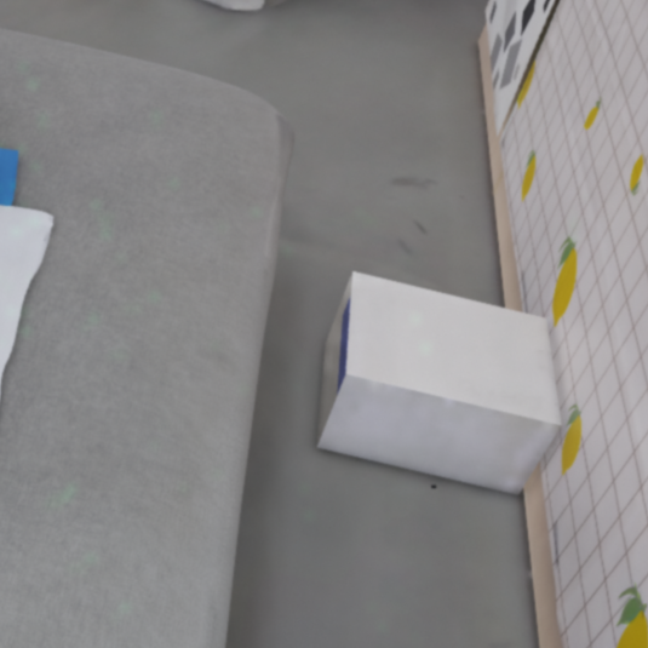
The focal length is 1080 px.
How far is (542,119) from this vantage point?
1809 millimetres

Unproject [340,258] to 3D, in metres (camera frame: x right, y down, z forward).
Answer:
(0.026, -0.106, 1.763)

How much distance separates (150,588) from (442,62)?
1.769 meters

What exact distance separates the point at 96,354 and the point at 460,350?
61.8 cm

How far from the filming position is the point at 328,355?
1536mm

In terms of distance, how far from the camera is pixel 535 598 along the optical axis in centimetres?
135.3

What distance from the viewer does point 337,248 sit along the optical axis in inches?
70.05

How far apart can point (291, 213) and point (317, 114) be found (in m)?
0.339

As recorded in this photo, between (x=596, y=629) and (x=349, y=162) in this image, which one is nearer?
(x=596, y=629)

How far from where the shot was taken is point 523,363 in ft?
4.783

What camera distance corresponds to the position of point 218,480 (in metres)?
0.930

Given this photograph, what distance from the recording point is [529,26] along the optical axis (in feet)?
6.495

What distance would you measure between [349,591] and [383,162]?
37.33 inches

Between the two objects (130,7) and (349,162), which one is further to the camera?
(130,7)

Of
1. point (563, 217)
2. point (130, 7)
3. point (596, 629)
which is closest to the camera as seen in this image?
point (596, 629)

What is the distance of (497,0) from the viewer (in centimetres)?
230.7

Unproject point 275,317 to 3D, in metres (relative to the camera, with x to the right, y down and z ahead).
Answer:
(-0.073, -0.009, 1.614)

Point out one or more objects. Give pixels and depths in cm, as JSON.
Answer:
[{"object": "white box", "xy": [424, 408], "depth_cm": 138.4}]
